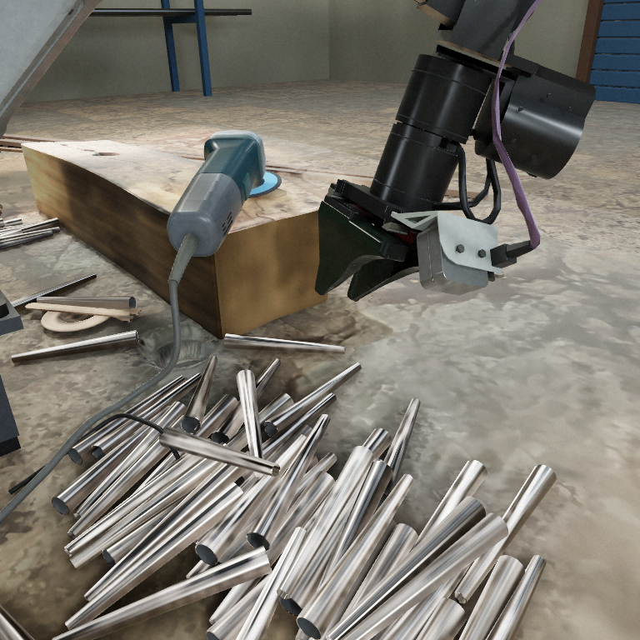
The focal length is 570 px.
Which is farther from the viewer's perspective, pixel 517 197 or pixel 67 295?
pixel 67 295

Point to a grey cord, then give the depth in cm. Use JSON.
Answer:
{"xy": [76, 437], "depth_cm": 54.8}

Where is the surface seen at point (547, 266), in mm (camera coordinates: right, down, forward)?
(384, -91, 968)

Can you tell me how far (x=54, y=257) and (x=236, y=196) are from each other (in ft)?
1.832

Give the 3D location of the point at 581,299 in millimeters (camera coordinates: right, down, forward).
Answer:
(388, -30, 854)

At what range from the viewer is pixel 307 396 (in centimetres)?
63.2

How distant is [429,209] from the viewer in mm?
434

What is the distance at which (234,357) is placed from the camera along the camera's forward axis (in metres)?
0.741

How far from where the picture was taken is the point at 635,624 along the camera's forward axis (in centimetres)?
40.5

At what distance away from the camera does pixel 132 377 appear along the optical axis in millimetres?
708

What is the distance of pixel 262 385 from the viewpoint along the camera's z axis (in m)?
0.662

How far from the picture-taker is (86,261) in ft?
3.491

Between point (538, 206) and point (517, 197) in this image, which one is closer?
point (517, 197)

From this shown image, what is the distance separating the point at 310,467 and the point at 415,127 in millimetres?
313

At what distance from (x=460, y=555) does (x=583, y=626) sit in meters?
0.094

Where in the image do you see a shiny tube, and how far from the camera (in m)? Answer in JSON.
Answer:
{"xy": [103, 300], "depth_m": 0.850}

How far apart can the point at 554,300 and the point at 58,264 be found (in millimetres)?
855

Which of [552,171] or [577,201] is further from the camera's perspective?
[577,201]

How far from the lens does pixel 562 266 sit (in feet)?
3.169
